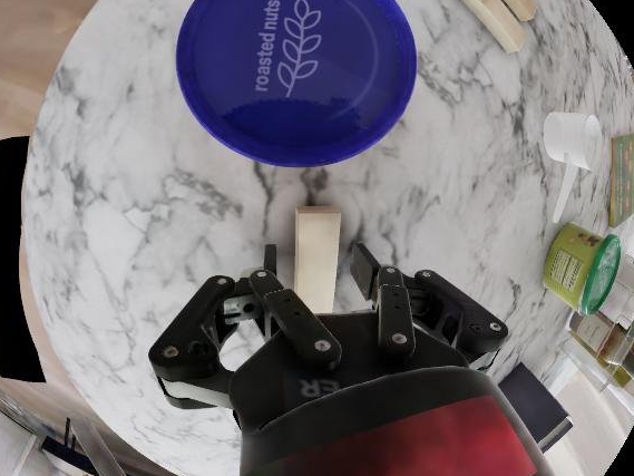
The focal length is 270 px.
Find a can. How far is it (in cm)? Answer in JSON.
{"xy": [576, 263], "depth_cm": 14.9}
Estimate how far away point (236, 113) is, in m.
0.086
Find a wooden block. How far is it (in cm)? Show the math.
Pixel: (314, 273)
Endpoints: (295, 259), (337, 259)
Size in the image = 337 - 295 = 42 px
Actual size ~ 2.6 cm
Depth = focal length * actual size / size in the image = 270 * 2.6 / 42 = 16.7 cm
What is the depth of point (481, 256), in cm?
18.7
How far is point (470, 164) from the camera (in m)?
0.157
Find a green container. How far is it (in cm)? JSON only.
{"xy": [584, 298], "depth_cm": 13.6}
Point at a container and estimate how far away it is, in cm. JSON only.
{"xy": [283, 48], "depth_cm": 7.6}
